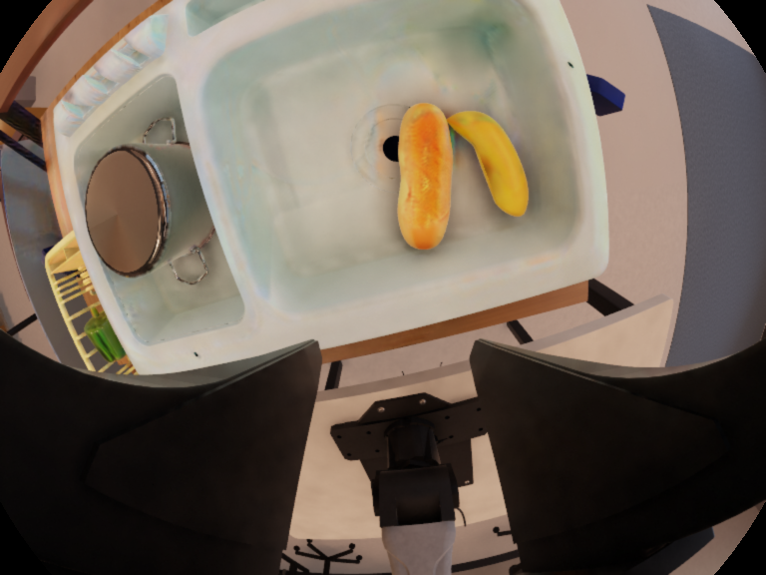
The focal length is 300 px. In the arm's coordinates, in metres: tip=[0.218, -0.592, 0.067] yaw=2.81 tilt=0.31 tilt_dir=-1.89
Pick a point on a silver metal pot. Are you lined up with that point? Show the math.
Silver metal pot: pixel (165, 209)
Going straight down, the gripper lands at: (391, 268)
Gap right in the image ≈ -0.129 m
Gap up in the image ≈ 0.052 m
Image right, in the arm's axes = (cos(yaw), sin(yaw)) = (cos(2.81), sin(2.81)) = (-0.946, 0.326)
Image up, in the arm's axes = (-sin(yaw), cos(yaw)) = (-0.326, -0.946)
Move = gap right × image right + gap up × image up = -0.129 × (-0.946, 0.326) + 0.052 × (-0.326, -0.946) = (0.105, -0.091) m
New position = tip + move = (0.218, -0.592) + (0.105, -0.091) = (0.323, -0.683) m
Distance to move = √(0.105² + (-0.091)²) = 0.139 m
Lined up (within 0.02 m)? 0.139 ≥ 0.02, so no
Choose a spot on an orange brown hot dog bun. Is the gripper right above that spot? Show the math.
Orange brown hot dog bun: pixel (427, 148)
Going straight down, the gripper lands at: (391, 268)
Gap right in the image ≈ 0.021 m
Gap up in the image ≈ 0.077 m
Image right, in the arm's axes = (cos(yaw), sin(yaw)) = (cos(2.81), sin(2.81)) = (-0.946, 0.326)
Image up, in the arm's axes = (-sin(yaw), cos(yaw)) = (-0.326, -0.946)
Move = gap right × image right + gap up × image up = 0.021 × (-0.946, 0.326) + 0.077 × (-0.326, -0.946) = (-0.045, -0.066) m
New position = tip + move = (0.218, -0.592) + (-0.045, -0.066) = (0.173, -0.658) m
Distance to move = √((-0.045)² + (-0.066)²) = 0.080 m
Lined up (within 0.02 m)? 0.080 ≥ 0.02, so no
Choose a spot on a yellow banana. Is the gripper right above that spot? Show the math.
Yellow banana: pixel (499, 147)
Going straight down, the gripper lands at: (391, 268)
Gap right in the image ≈ 0.067 m
Gap up in the image ≈ 0.081 m
Image right, in the arm's axes = (cos(yaw), sin(yaw)) = (cos(2.81), sin(2.81)) = (-0.946, 0.326)
Image up, in the arm's axes = (-sin(yaw), cos(yaw)) = (-0.326, -0.946)
Move = gap right × image right + gap up × image up = 0.067 × (-0.946, 0.326) + 0.081 × (-0.326, -0.946) = (-0.090, -0.055) m
New position = tip + move = (0.218, -0.592) + (-0.090, -0.055) = (0.128, -0.647) m
Distance to move = √((-0.090)² + (-0.055)²) = 0.105 m
Lined up (within 0.02 m)? 0.105 ≥ 0.02, so no
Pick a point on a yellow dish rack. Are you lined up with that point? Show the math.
Yellow dish rack: pixel (64, 249)
Going straight down, the gripper lands at: (391, 268)
Gap right in the image ≈ -0.335 m
Gap up in the image ≈ 0.030 m
Image right, in the arm's axes = (cos(yaw), sin(yaw)) = (cos(2.81), sin(2.81)) = (-0.946, 0.326)
Image up, in the arm's axes = (-sin(yaw), cos(yaw)) = (-0.326, -0.946)
Move = gap right × image right + gap up × image up = -0.335 × (-0.946, 0.326) + 0.030 × (-0.326, -0.946) = (0.307, -0.138) m
New position = tip + move = (0.218, -0.592) + (0.307, -0.138) = (0.525, -0.730) m
Distance to move = √(0.307² + (-0.138)²) = 0.337 m
Lined up (within 0.02 m)? 0.337 ≥ 0.02, so no
